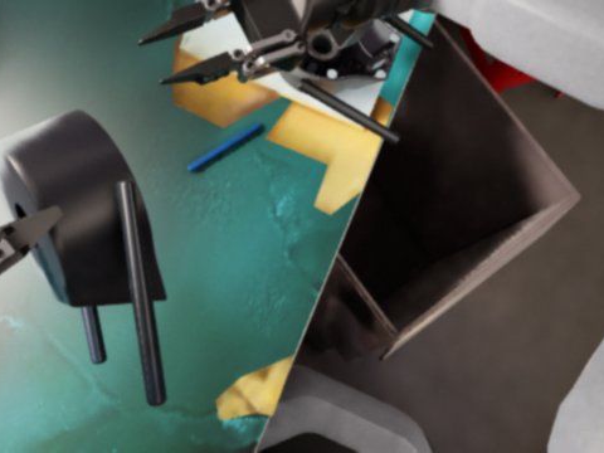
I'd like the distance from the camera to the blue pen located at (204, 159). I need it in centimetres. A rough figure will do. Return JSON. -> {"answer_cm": 71}
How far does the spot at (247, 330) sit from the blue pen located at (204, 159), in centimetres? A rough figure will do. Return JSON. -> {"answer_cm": 21}
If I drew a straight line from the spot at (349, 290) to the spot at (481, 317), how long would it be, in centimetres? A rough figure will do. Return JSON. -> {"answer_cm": 74}
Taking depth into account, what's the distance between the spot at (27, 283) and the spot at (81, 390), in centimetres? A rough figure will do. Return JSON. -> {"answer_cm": 13}
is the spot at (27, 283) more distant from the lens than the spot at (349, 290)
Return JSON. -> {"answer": false}
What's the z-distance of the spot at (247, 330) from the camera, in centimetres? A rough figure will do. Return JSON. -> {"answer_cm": 68}
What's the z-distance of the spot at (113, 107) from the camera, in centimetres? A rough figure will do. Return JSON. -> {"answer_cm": 72}
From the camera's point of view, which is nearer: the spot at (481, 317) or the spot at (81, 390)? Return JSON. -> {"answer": "spot at (81, 390)"}
